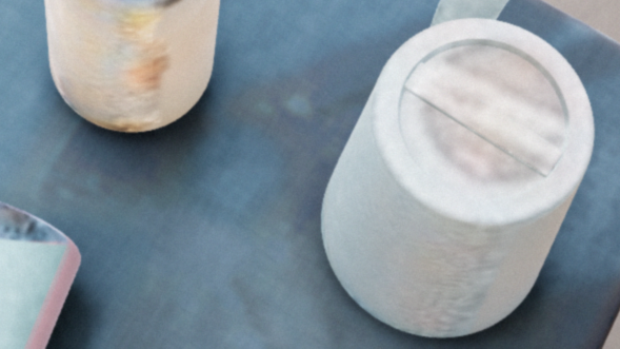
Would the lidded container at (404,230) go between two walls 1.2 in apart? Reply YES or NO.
NO
